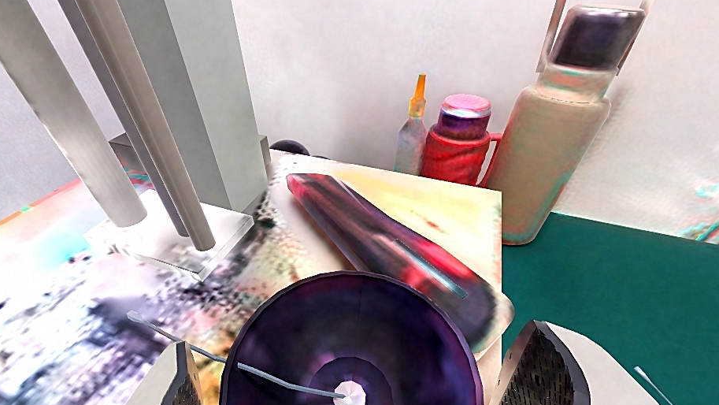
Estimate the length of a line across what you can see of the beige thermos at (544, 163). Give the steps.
Actual size ≈ 8.6 cm
Edge pixels: (501, 138), (570, 179)
Size in the image = sqrt((570 - 501)^2 + (179 - 138)^2) = 80 px
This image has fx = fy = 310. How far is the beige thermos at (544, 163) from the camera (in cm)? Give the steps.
Distance from the camera = focal length * actual size / size in the image = 310 * 8.6 / 80 = 33.3 cm
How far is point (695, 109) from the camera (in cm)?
35.0
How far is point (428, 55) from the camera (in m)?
0.41
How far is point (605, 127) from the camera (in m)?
0.39
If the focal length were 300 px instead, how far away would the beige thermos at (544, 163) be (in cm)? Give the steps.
Distance from the camera = focal length * actual size / size in the image = 300 * 8.6 / 80 = 32.2 cm
